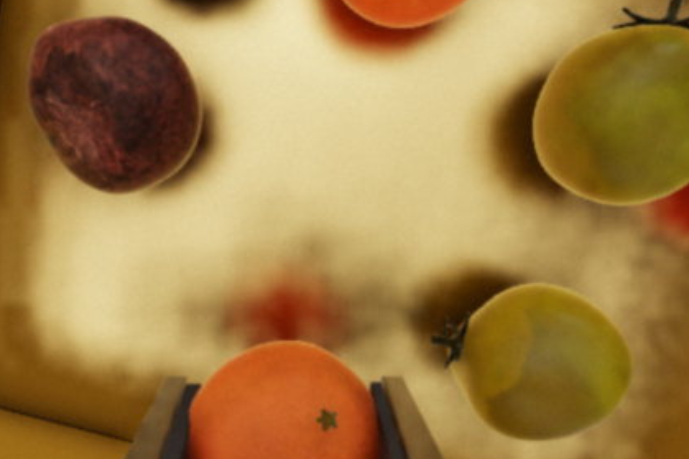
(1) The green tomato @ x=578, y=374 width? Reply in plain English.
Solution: Approximately 1.4 in.
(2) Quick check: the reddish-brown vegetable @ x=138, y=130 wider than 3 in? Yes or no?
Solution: No.
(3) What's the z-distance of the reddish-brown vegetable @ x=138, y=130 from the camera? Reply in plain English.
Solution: It's 3.8 in away.
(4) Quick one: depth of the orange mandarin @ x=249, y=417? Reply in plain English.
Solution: Roughly 3.1 in.
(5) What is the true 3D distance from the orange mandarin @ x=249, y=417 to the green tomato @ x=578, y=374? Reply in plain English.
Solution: Somewhere around 2.7 in.
